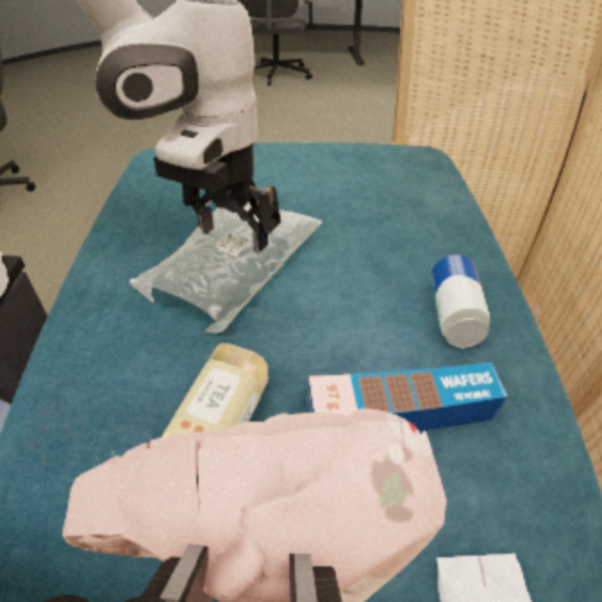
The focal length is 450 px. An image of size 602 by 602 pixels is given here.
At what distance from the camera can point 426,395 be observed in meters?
0.451

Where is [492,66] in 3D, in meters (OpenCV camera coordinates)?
(0.473, -0.562, 0.913)

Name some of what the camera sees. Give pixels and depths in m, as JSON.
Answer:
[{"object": "pink floral fabric", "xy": [376, 465], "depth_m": 0.135}, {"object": "clear plastic bag", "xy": [192, 272], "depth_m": 0.581}]

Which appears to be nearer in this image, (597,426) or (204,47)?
(204,47)

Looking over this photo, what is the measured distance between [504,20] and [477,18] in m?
0.065

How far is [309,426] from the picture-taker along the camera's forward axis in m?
0.169

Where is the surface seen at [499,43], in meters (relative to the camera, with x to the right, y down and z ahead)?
(0.480, -0.603, 0.865)

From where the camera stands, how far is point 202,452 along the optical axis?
145 millimetres

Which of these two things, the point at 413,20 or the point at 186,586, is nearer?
the point at 186,586

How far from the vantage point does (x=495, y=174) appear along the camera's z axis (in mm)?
1113

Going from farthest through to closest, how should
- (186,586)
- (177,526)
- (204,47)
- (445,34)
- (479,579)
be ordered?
1. (445,34)
2. (204,47)
3. (479,579)
4. (177,526)
5. (186,586)

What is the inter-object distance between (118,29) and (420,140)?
0.890 m

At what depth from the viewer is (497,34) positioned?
0.852m

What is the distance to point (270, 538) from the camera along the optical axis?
0.402 ft

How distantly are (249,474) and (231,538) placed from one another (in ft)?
0.074

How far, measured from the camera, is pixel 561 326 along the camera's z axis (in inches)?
41.02

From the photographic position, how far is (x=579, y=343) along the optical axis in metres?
0.950

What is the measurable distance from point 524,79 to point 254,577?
3.767ft
